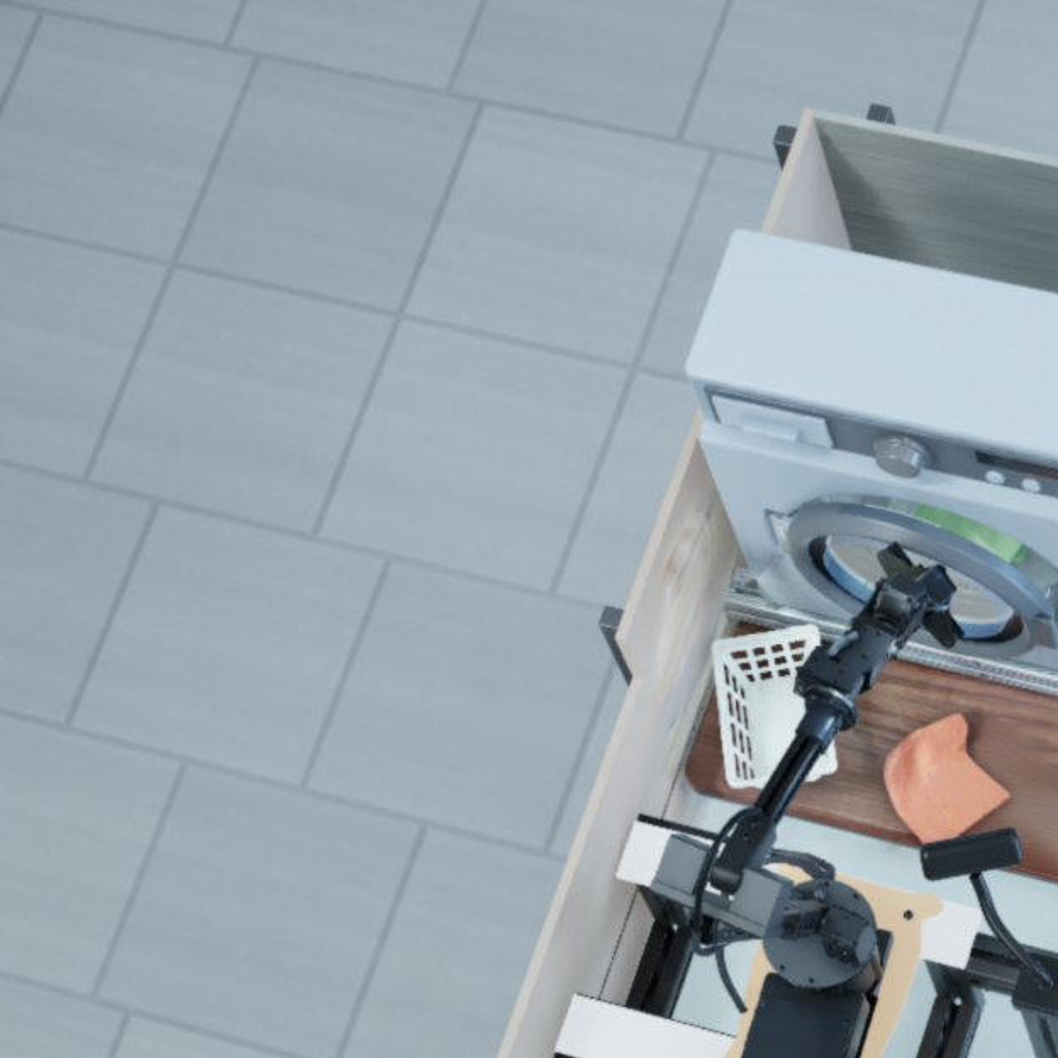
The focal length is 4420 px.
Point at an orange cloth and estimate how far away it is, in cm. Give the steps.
Location: (933, 760)
Endpoints: (911, 734), (967, 827)
Apparent size = √((967 - 911)² + (827 - 734)²) = 109 px
True size ≈ 10.3 cm
Distance from the camera = focal length · true size / apparent size = 4420 · 10.3 / 109 = 417.7 cm
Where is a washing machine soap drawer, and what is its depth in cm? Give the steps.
Location: (735, 409)
Endpoints: (715, 409), (828, 435)
Apparent size = √((828 - 715)² + (435 - 409)²) = 116 px
True size ≈ 10.1 cm
Distance from the camera = focal length · true size / apparent size = 4420 · 10.1 / 116 = 384.8 cm
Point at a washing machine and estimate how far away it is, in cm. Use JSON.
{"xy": [1043, 385], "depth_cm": 363.4}
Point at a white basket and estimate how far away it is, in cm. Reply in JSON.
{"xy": [762, 702], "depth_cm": 408.9}
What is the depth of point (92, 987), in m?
5.060
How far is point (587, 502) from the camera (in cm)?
519.3
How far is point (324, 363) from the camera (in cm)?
534.2
